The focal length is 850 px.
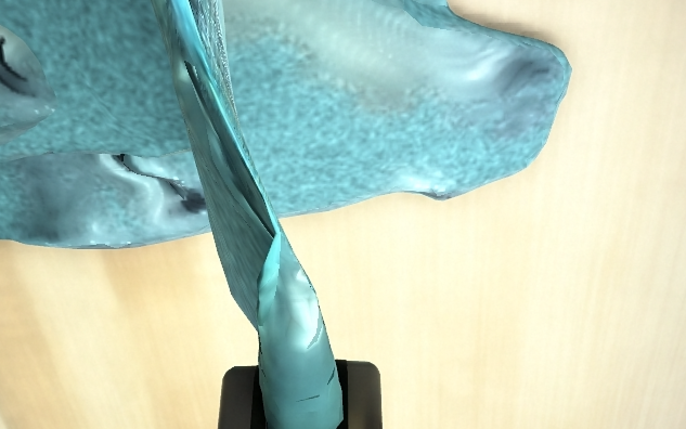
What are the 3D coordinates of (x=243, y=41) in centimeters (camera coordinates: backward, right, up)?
(-19.9, -2.3, 4.1)

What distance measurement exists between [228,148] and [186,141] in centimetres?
9.6

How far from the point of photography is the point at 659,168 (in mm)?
249

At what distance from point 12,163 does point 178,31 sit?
114 millimetres

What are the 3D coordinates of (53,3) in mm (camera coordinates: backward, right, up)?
(-185, -64, 46)

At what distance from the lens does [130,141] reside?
212mm

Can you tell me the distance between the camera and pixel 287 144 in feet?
0.729

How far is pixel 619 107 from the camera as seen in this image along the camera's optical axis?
9.23 inches

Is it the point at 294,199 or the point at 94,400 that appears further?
the point at 94,400

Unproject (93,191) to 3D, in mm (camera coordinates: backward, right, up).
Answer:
(-227, -67, 6)

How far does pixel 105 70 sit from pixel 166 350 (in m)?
0.117

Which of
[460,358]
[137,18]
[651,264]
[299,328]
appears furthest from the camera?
[460,358]

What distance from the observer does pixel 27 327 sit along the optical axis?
0.271 m

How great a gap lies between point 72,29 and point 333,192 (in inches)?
3.25

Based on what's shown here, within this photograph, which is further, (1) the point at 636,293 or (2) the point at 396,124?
(1) the point at 636,293

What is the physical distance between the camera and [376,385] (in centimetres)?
11.1

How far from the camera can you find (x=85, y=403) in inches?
11.69

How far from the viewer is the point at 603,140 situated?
24.1 cm

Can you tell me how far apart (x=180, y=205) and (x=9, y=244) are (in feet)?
0.189

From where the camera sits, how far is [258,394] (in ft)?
0.356

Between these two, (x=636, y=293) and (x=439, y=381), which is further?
(x=439, y=381)

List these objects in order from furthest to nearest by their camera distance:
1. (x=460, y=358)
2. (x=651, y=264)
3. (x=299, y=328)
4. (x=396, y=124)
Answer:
(x=460, y=358) → (x=651, y=264) → (x=396, y=124) → (x=299, y=328)

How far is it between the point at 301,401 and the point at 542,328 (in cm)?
20.1
